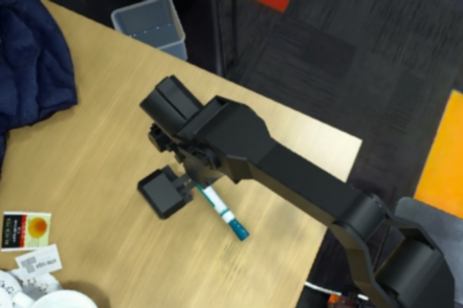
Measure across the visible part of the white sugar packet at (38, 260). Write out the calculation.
Actual size ~ 3.7 cm
Edge pixels: (35, 250), (43, 274)
Apparent size = sqrt((43 - 35)**2 + (274 - 250)**2) = 25 px
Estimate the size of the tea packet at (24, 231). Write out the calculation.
Actual size ~ 6.4 cm
Edge pixels: (2, 231), (49, 233)
Apparent size = sqrt((49 - 2)**2 + (233 - 231)**2) = 47 px
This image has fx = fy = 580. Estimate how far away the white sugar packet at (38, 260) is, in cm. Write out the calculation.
Depth = focal length * actual size / apparent size = 580 * 3.7 / 25 = 85.8 cm
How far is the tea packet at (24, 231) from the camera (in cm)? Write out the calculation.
Depth = focal length * actual size / apparent size = 580 * 6.4 / 47 = 79.0 cm
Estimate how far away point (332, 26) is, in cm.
191.6
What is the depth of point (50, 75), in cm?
89.4
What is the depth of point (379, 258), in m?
0.913
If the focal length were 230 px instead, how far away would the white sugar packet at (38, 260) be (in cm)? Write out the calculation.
Depth = focal length * actual size / apparent size = 230 * 3.7 / 25 = 34.0 cm
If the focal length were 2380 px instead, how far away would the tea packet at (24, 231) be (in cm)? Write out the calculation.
Depth = focal length * actual size / apparent size = 2380 * 6.4 / 47 = 324.1 cm
